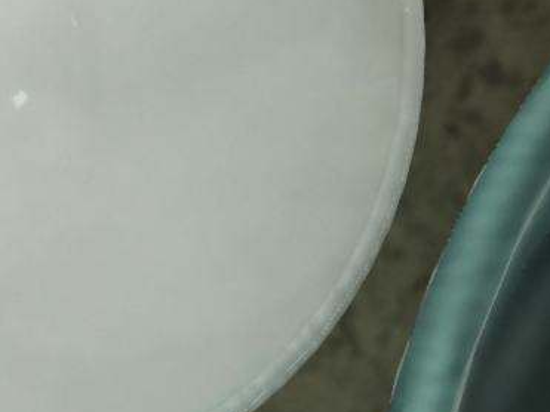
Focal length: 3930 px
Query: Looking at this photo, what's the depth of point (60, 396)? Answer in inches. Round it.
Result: It's about 20 in away.
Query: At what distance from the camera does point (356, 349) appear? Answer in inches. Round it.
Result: 22 in from the camera.
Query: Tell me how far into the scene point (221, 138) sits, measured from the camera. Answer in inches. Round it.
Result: Roughly 21 in from the viewpoint.
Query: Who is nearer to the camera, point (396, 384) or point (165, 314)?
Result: Point (396, 384), by the look of it.
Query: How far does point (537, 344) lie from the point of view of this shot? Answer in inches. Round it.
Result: Around 21 in.
